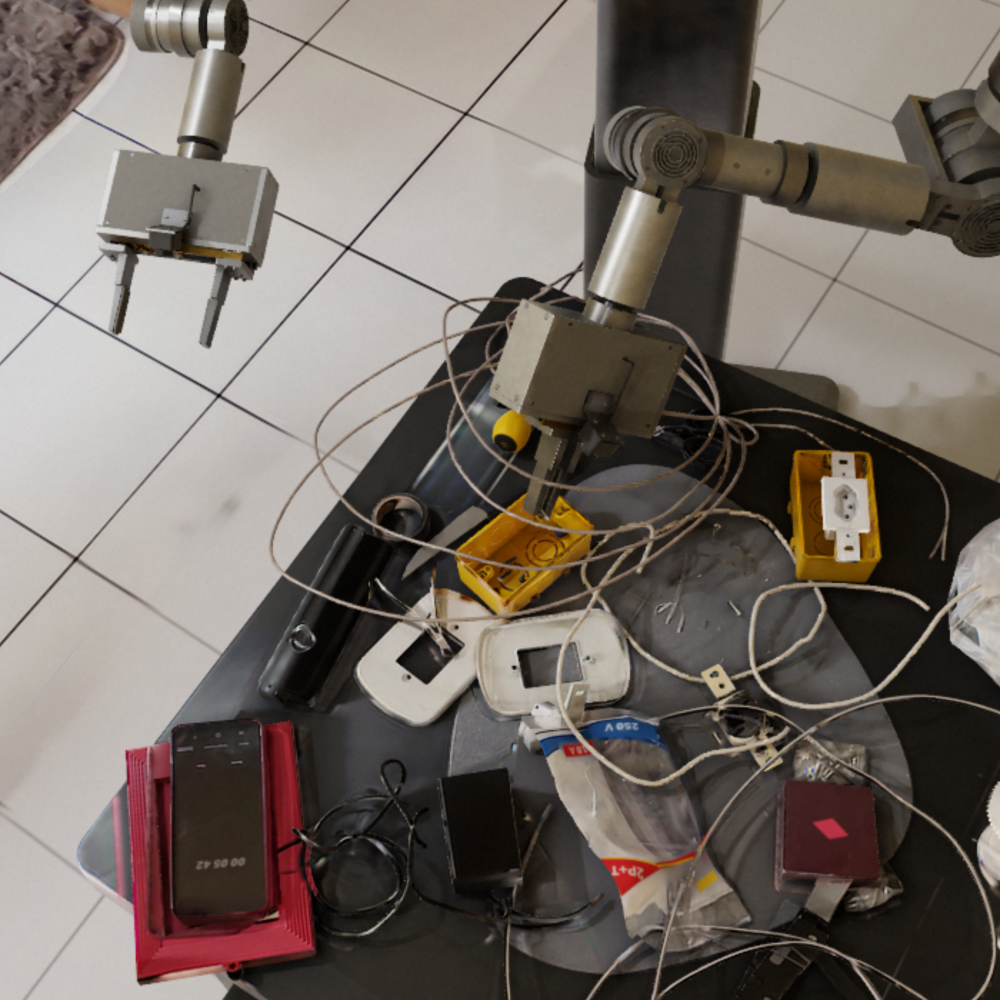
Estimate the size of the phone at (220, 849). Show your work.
Real span ≈ 16.3 cm
Endpoints: (219, 721), (222, 922)
Span in pixels = √((222 − 219)² + (922 − 721)²) = 201 px
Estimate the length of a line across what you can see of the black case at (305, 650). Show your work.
Real span ≈ 4.9 cm
Endpoints: (282, 638), (333, 665)
Span in pixels = √((333 − 282)² + (665 − 638)²) = 58 px
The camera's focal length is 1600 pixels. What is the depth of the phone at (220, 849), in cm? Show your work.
Depth = focal length × real span / span in pixels = 1600 × 16.3 / 201 = 129.8 cm
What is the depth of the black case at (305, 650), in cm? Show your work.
Depth = focal length × real span / span in pixels = 1600 × 4.9 / 58 = 135.2 cm
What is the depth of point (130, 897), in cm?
125.1
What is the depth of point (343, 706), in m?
1.32
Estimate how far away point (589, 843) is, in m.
1.20
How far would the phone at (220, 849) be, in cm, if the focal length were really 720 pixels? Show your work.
Depth = focal length × real span / span in pixels = 720 × 16.3 / 201 = 58.4 cm
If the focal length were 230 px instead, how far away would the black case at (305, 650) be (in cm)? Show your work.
Depth = focal length × real span / span in pixels = 230 × 4.9 / 58 = 19.4 cm
